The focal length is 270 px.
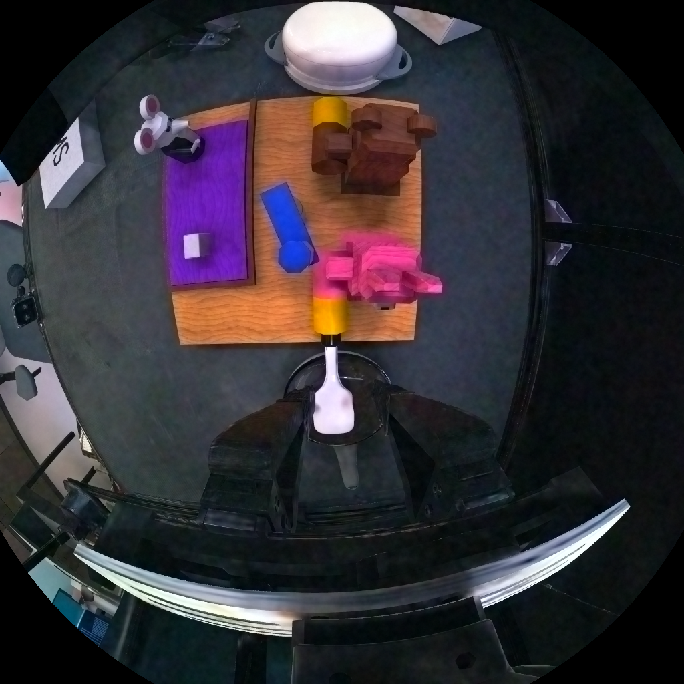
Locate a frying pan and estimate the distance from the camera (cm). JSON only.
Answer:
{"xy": [349, 460], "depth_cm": 30.5}

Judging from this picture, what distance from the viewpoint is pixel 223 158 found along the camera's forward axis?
0.164 metres

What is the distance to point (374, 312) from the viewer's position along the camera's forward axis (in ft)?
0.741

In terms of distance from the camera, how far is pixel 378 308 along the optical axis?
0.505 ft

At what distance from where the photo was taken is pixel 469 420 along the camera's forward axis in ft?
0.252

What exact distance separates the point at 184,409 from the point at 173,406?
18 millimetres

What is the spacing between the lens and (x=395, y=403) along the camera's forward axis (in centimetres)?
11.0

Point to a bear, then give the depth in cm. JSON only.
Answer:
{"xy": [390, 135], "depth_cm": 10.4}

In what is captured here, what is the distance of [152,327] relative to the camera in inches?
10.35

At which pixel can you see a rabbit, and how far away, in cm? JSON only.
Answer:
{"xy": [342, 280], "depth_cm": 18.0}

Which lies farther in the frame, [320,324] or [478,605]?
[320,324]

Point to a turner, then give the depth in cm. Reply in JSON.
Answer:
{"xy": [332, 419], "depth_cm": 24.3}

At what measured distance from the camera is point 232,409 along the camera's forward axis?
1.008 ft

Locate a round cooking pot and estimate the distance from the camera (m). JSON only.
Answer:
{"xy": [337, 43], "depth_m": 0.124}

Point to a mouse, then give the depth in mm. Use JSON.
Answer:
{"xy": [161, 133], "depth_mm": 105}

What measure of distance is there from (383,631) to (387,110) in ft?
0.571

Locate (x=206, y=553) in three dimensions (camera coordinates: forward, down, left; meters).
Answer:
(0.045, 0.051, 0.032)

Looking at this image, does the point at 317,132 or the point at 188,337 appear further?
the point at 188,337

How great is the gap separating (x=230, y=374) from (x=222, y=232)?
0.543ft

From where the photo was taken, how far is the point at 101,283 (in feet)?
0.774

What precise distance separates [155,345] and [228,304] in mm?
145

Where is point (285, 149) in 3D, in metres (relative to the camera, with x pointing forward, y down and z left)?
(0.172, -0.153, 0.045)

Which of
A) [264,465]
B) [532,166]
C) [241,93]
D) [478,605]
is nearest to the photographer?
[478,605]
